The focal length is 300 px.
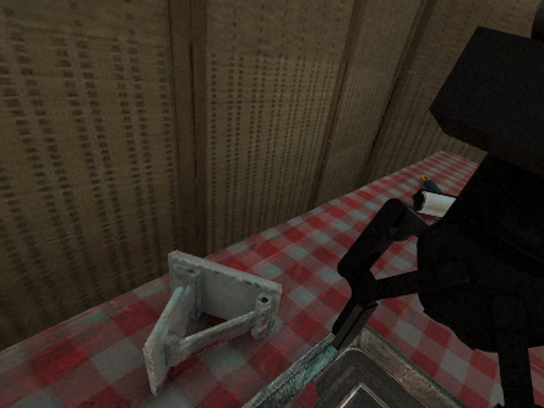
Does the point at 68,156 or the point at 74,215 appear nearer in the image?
the point at 68,156

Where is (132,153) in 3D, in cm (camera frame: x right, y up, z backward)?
(-22.0, 7.1, -56.6)

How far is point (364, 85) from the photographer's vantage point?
3.401ft

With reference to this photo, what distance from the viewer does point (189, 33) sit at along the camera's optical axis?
0.542 m

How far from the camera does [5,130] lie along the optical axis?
1.490ft

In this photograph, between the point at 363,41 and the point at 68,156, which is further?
the point at 363,41

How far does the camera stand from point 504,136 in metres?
0.080

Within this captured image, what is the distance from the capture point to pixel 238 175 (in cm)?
75.3

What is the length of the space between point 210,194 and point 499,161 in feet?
2.085

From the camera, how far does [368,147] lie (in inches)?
53.65

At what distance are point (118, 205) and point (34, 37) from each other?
0.798ft

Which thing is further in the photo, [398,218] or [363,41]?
[363,41]

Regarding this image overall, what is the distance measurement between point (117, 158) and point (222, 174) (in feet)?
0.709

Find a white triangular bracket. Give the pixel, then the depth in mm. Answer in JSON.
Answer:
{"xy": [222, 294], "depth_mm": 290}

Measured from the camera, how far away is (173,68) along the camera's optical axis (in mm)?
549

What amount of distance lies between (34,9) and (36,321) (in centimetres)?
47.1

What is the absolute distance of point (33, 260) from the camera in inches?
20.92

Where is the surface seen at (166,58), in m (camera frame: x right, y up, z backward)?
(-0.150, 0.212, -0.542)
